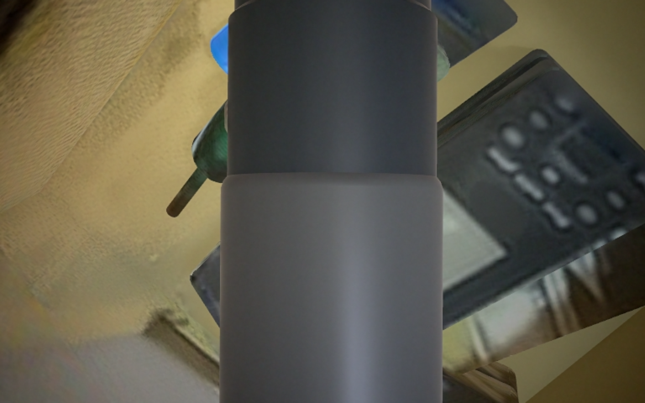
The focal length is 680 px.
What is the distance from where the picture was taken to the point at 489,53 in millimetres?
213

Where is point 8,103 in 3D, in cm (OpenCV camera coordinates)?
(-7.8, -2.4, 16.9)

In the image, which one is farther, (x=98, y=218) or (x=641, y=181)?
(x=98, y=218)

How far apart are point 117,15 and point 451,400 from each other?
0.521ft

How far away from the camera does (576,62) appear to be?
0.689ft

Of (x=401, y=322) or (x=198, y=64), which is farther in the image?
(x=198, y=64)

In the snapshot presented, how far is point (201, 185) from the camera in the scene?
0.24m

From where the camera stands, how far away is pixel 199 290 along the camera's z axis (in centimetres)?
21.8

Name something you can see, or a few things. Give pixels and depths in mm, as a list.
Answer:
- phone (502, 375): 240 mm

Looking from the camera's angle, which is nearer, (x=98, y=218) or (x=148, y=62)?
(x=148, y=62)

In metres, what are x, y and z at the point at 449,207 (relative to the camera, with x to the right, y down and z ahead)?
(0.036, 0.002, 0.195)

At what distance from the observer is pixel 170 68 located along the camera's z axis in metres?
0.23

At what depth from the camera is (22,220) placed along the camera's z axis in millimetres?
242

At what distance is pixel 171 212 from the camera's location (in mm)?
247

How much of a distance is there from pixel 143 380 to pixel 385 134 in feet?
0.58

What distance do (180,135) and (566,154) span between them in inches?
5.12

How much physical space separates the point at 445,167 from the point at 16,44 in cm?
11.3

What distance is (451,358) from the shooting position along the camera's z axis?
0.745 feet
